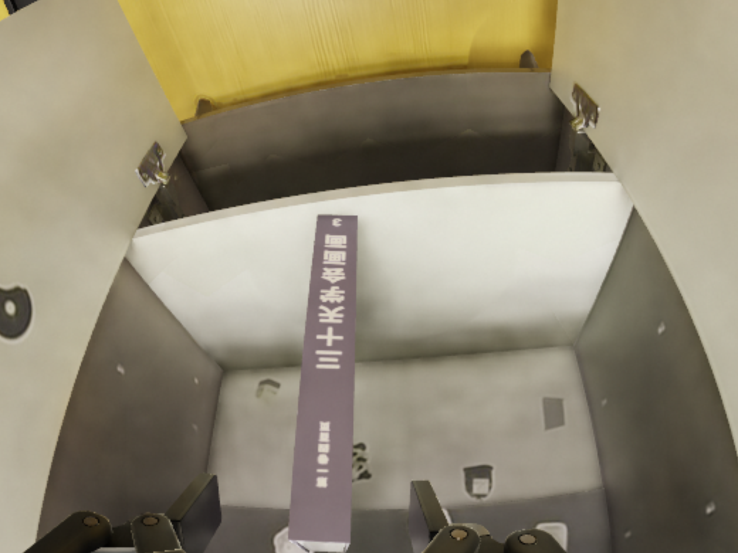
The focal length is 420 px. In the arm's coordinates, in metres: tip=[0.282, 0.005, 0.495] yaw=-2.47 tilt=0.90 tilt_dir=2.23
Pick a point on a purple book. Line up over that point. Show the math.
Purple book: at (314, 504)
Going straight down, the gripper lands at: (348, 29)
Gap right in the picture ≈ -0.006 m
Gap up in the picture ≈ -0.077 m
Picture right, in the arm's axes = (cos(yaw), sin(yaw)) = (cos(-2.47), sin(-2.47)) = (-0.783, -0.622)
Picture up, in the arm's axes = (-sin(yaw), cos(yaw)) = (0.622, -0.783)
Move = gap right · picture right + gap up · picture up = -0.006 · (-0.783, -0.622) + (-0.077) · (0.622, -0.783) = (-0.043, 0.064) m
Target = tip + move = (0.282, 0.005) + (-0.043, 0.064) = (0.239, 0.069) m
Length of the move = √((-0.043)² + 0.064²) = 0.077 m
Already lined up (within 0.02 m)? 0.077 ≥ 0.02, so no
